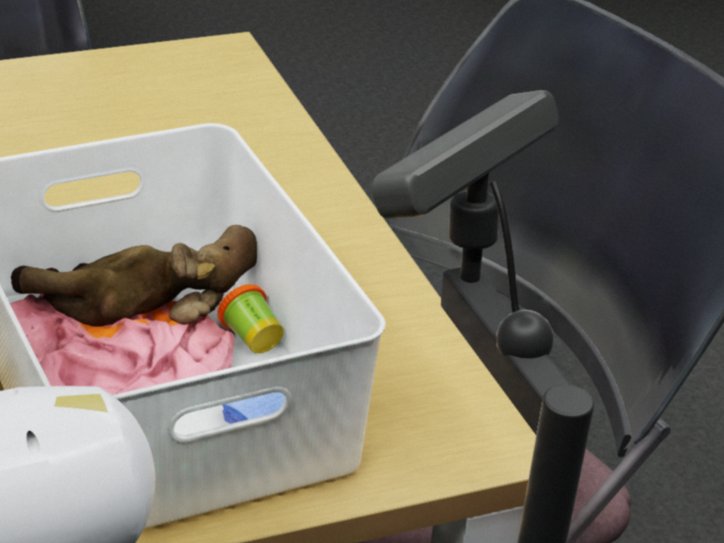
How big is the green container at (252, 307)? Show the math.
Actual size ≈ 6.8 cm
Opposite edges: (228, 293), (277, 342)
Size in the image = √((277 − 228)² + (342 − 293)²) = 69 px
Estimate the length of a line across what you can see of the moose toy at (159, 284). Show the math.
Actual size ≈ 20.0 cm
Opposite edges: (51, 305), (253, 266)
Size in the image = √((253 − 51)² + (305 − 266)²) = 206 px
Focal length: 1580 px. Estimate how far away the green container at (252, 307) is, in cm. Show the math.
Distance = focal length × actual size ÷ size in the image = 1580 × 6.8 ÷ 69 = 155.7 cm
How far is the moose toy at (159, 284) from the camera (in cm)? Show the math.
Distance = focal length × actual size ÷ size in the image = 1580 × 20.0 ÷ 206 = 153.4 cm
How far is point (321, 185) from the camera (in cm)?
179.4
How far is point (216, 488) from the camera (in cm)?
133.3
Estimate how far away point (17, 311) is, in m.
1.51
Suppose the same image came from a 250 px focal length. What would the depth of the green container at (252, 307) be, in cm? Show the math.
Distance = focal length × actual size ÷ size in the image = 250 × 6.8 ÷ 69 = 24.6 cm
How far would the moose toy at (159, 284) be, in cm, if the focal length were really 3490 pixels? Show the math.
Distance = focal length × actual size ÷ size in the image = 3490 × 20.0 ÷ 206 = 338.8 cm
